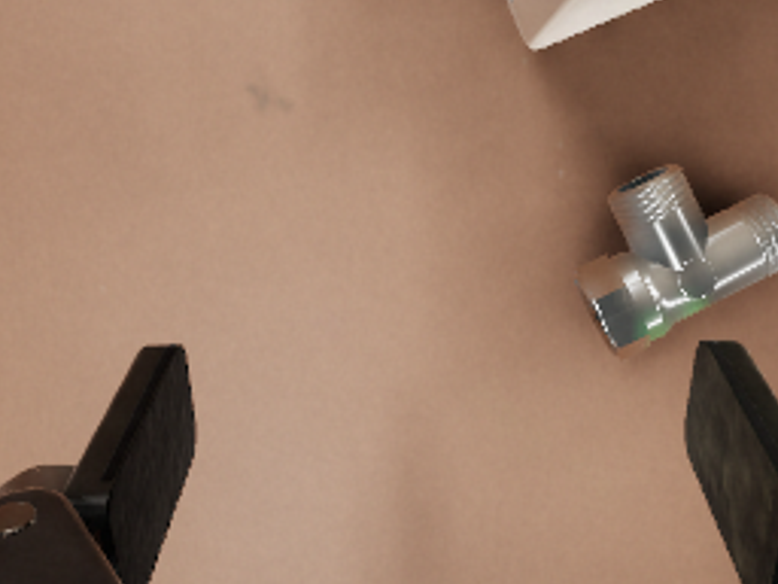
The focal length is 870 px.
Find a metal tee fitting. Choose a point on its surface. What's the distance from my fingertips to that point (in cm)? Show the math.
Where the fingertips would meet: pixel (439, 350), depth ~ 15.4 cm
Metal tee fitting: pixel (697, 272), depth ~ 22.2 cm
Ahead = object depth - fingertip depth = 22.2 - 15.4 = 6.8 cm
Right of the fingertips ~ 6.7 cm
Down from the fingertips ~ -1.1 cm
Distance = sqrt(ahead**2 + right**2 + down**2) = sqrt(6.8**2 + 6.7**2 + (-1.1)**2) = 9.6 cm
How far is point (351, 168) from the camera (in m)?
0.243
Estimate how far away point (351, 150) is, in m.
0.243
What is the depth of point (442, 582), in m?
0.264
